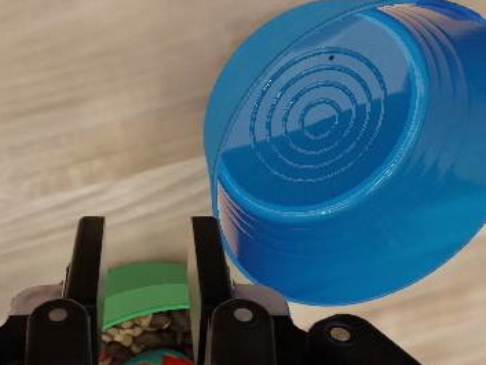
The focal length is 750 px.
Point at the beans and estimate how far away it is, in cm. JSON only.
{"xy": [165, 338], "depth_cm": 31.7}
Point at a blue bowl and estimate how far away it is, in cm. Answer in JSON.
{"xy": [364, 175], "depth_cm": 32.2}
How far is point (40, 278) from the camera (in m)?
0.315
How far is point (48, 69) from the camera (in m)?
0.272
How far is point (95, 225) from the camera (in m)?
0.184
